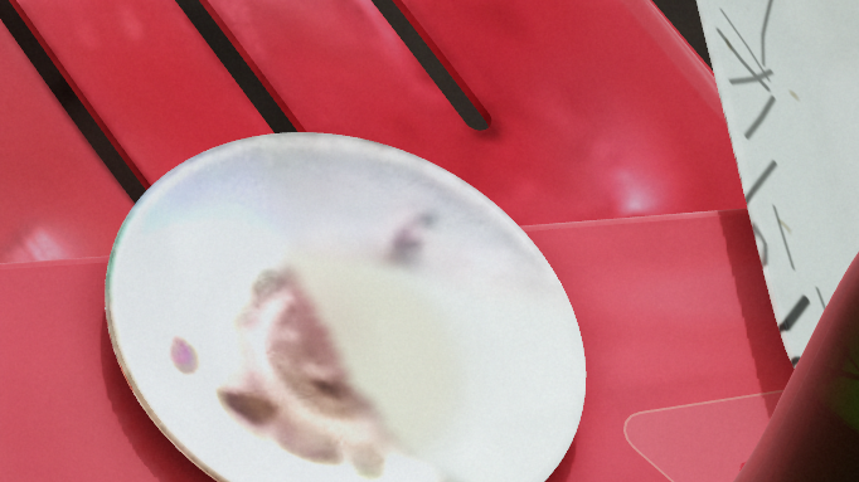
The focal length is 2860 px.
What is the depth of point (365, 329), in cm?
74.6
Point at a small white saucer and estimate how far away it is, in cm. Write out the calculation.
Pixel: (299, 390)
Edge pixels: (122, 223), (569, 446)
Apparent span = sqrt((569 - 122)**2 + (446 - 223)**2) = 500 px
Real span ~ 12.7 cm
Depth = focal length * real span / apparent span = 2860 * 12.7 / 500 = 72.6 cm
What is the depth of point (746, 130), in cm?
80.1
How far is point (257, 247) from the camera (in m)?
0.750
